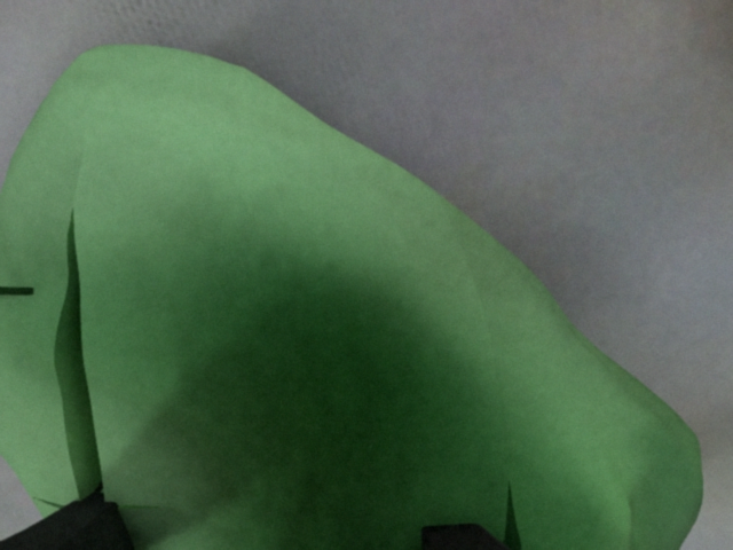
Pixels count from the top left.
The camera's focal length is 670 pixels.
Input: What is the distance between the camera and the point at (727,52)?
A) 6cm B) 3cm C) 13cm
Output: C) 13cm
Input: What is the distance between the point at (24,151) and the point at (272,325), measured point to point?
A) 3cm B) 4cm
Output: B) 4cm
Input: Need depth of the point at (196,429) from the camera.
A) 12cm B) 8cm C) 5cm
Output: B) 8cm
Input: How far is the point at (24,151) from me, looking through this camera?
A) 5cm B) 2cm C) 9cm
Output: C) 9cm
